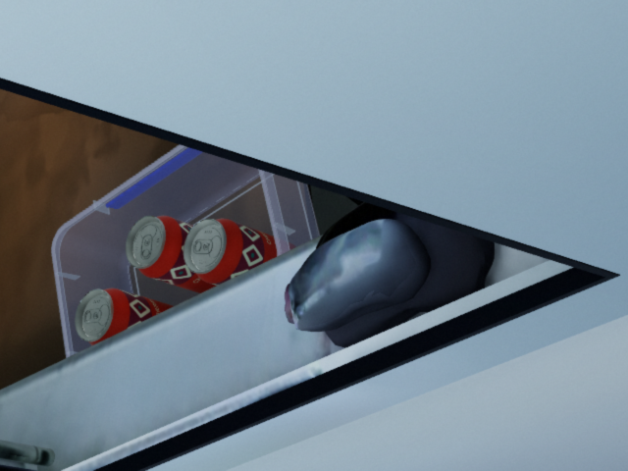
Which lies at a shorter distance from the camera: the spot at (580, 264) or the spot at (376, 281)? the spot at (580, 264)
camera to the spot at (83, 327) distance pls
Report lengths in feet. 4.7 feet
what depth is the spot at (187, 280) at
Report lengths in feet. 4.7 feet
